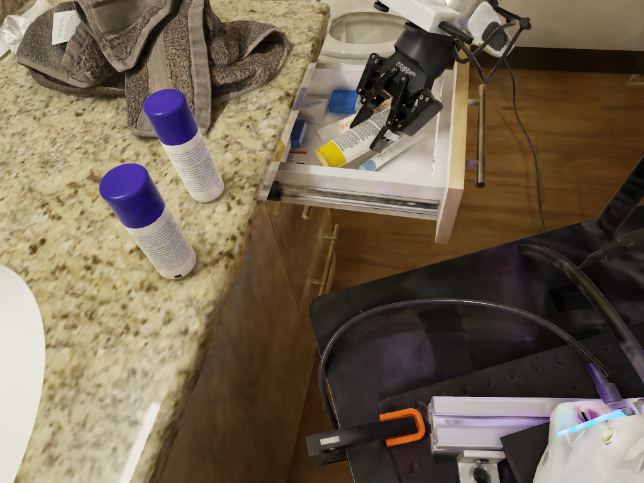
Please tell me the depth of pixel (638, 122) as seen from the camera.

Roughly 1600 millimeters from the viewpoint.

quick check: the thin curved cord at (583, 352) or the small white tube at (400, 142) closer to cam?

The thin curved cord is nearer the lens.

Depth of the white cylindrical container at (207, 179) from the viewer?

Close to 425 millimeters.

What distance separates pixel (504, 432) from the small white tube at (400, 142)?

About 422 millimeters apart.

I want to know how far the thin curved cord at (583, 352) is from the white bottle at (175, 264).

Close to 359 millimeters.

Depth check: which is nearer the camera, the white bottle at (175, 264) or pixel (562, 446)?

Pixel (562, 446) is closer.

